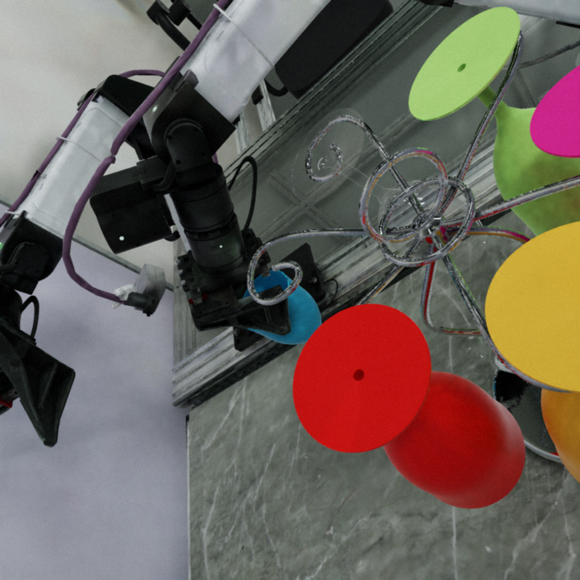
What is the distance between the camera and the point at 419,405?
20.2 cm

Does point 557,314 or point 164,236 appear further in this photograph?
point 164,236

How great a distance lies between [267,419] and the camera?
725mm

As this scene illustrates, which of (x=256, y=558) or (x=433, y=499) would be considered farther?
(x=256, y=558)

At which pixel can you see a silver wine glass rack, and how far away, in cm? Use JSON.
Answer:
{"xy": [519, 401], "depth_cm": 47.9}

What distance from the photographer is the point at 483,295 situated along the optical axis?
1.903ft

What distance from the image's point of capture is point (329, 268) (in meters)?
0.79

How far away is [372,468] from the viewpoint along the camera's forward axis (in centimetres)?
57.4

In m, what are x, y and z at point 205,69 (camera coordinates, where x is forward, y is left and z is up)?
(0.376, 0.068, 0.178)

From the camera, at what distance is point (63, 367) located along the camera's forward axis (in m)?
0.47

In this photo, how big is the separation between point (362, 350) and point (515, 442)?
0.15m

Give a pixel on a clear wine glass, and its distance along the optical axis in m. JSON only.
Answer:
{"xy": [332, 166], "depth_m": 0.321}

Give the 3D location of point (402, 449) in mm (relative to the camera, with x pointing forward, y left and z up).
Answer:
(275, -67, -94)

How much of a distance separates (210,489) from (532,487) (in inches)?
18.81

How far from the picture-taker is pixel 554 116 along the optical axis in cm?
22.6

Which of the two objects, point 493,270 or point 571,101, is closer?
point 571,101

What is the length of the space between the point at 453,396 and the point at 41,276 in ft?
1.48

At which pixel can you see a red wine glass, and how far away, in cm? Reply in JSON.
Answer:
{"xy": [342, 369], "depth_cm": 23.7}

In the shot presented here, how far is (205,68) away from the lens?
0.38 m

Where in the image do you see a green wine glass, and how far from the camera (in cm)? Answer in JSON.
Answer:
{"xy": [493, 42], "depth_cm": 26.7}

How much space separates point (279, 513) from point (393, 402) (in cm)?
49.7
